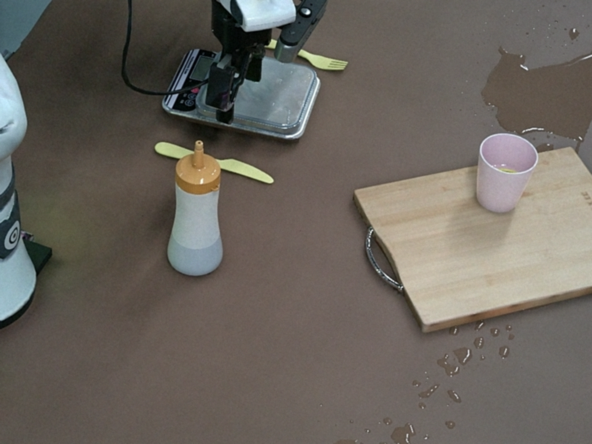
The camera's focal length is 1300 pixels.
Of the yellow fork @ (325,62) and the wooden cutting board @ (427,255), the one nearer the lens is the wooden cutting board.
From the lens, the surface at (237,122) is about 1.80 m away.
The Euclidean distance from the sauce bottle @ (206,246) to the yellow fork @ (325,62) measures 0.45 m.
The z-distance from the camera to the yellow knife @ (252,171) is 1.76 m.
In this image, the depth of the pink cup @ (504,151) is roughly 1.73 m.
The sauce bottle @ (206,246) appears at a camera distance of 1.60 m.
